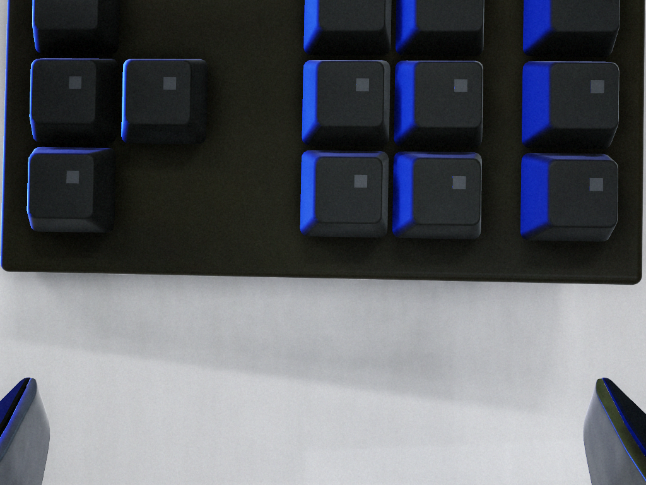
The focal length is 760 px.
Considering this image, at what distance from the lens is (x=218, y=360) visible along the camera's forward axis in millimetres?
183

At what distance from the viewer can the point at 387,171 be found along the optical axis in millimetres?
156

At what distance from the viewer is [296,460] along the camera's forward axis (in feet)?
0.606

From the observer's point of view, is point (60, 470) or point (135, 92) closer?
point (135, 92)

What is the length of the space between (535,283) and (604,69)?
2.45 inches

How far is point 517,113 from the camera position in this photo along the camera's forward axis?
0.512ft

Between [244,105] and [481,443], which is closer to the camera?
[244,105]

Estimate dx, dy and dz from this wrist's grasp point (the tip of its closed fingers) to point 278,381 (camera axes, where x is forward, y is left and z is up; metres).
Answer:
(0.060, 0.010, -0.007)

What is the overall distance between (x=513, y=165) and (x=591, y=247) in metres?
0.023

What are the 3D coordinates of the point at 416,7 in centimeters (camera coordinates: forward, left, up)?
(14.9, -1.8, 4.6)

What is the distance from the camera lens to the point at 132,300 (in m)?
0.182

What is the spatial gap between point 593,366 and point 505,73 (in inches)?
3.18

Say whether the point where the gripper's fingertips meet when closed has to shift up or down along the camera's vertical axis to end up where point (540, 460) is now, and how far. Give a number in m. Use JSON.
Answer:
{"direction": "down", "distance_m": 0.028}

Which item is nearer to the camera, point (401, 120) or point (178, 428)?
point (401, 120)

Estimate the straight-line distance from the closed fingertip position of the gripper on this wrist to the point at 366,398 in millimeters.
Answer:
64

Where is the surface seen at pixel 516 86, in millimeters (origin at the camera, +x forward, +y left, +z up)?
(156, -40, 32)

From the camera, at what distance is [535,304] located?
0.191 meters

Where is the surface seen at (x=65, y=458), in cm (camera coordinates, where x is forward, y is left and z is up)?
(18.0, 6.1, -5.1)

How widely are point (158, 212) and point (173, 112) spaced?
22 millimetres

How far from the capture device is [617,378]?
19.2 cm

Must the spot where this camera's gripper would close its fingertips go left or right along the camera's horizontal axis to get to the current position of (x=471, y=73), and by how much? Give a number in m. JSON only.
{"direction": "right", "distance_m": 0.030}

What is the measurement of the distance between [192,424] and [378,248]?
0.065m

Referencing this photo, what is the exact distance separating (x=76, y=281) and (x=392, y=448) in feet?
0.283

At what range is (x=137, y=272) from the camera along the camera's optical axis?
0.160m

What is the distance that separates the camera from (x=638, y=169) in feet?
0.507
